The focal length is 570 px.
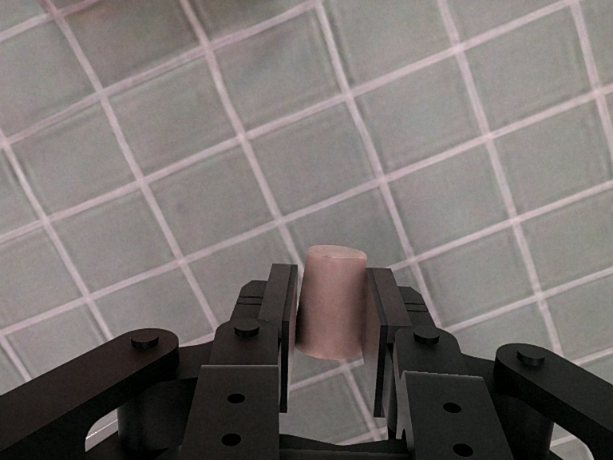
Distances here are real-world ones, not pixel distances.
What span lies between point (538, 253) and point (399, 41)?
11.1 cm

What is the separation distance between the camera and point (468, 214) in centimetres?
24.9

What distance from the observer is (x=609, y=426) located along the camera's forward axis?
0.085 meters

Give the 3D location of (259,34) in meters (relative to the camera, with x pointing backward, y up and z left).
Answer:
(-0.228, 0.078, 0.019)

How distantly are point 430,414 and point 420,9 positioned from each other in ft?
0.613

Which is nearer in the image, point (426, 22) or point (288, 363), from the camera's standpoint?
point (288, 363)

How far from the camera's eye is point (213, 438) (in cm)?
7.2

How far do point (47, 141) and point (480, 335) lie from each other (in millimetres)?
210

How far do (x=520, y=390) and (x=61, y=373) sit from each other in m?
0.078

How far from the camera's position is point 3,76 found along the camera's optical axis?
9.21 inches

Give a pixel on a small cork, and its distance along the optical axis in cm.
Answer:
(322, 327), 14.7 cm

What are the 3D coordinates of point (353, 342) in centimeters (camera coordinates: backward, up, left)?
(-15.0, -2.9, -1.2)

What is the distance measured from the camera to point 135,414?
0.337 ft

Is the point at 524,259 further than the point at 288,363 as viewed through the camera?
Yes

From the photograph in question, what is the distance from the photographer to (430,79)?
0.764 feet

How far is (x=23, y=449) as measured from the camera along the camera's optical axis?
7.9 cm

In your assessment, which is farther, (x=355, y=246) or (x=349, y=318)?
(x=355, y=246)

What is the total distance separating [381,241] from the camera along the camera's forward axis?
0.253 meters
